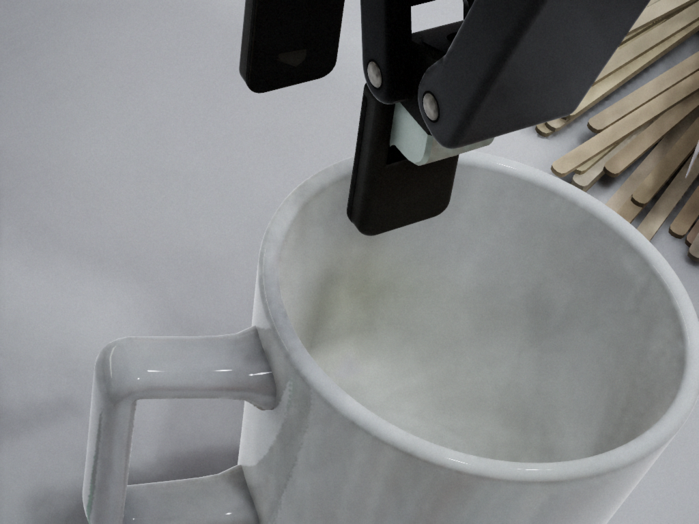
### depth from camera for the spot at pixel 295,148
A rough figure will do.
Estimated at 50 cm.

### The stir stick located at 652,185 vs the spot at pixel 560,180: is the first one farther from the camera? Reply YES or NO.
YES

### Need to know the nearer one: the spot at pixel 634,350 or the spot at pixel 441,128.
The spot at pixel 441,128 is closer.

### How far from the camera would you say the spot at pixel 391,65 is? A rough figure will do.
The camera is 31 cm from the spot at pixel 391,65.

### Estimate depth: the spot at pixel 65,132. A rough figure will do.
49 cm from the camera.

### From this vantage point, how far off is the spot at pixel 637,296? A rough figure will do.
38 cm.

